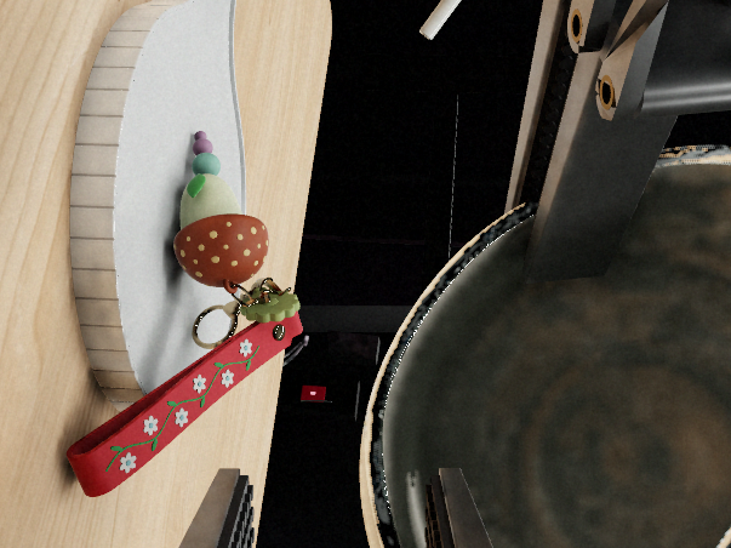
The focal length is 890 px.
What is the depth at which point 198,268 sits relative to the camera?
13.21 inches

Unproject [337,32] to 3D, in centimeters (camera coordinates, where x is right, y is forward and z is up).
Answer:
(-5.9, 190.2, 51.3)

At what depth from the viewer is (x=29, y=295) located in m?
0.264

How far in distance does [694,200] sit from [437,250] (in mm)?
1260

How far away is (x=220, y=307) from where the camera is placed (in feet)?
1.234

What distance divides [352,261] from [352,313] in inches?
4.30

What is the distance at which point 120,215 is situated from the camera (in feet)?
0.969

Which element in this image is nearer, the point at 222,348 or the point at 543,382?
the point at 543,382

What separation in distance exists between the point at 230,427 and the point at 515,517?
0.278 metres

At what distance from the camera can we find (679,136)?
1.831m

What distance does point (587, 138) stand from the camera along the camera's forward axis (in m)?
0.189

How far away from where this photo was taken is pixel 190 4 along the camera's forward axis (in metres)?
0.358

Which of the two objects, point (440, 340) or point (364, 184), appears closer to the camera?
point (440, 340)

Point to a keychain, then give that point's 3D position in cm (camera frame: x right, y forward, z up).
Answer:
(217, 229), at (-5.5, 33.1, 1.6)

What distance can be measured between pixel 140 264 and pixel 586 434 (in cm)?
16.2

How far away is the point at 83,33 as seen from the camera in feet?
0.960

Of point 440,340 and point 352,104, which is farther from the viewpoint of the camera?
point 352,104

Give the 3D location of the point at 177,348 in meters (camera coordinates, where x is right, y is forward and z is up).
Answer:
(-0.075, 0.359, -0.030)
